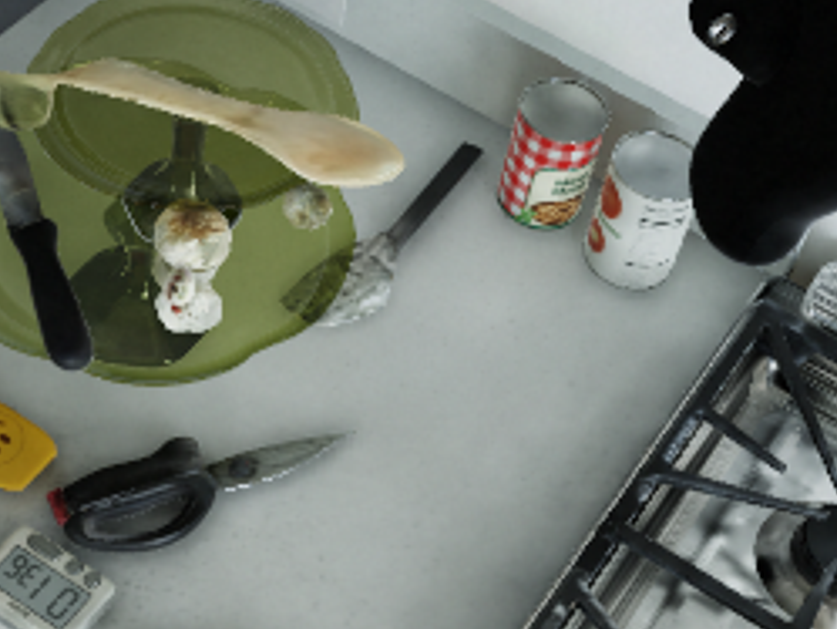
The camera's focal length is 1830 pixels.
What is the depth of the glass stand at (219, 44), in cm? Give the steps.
Actual size ≈ 19.4 cm
Endpoints: (67, 22), (339, 62)
Size in pixels = √((339 − 67)² + (62 − 22)²) = 275 px
Depth = focal length × actual size / size in pixels = 1830 × 19.4 / 275 = 129.1 cm
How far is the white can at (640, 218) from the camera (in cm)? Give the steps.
Actual size ≈ 13.2 cm
Endpoints: (617, 288), (668, 134)
Size in pixels = √((668 − 617)² + (288 − 134)²) = 162 px
Depth = focal length × actual size / size in pixels = 1830 × 13.2 / 162 = 149.1 cm
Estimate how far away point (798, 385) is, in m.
1.38
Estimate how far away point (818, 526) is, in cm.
133.2
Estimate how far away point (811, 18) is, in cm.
96.6
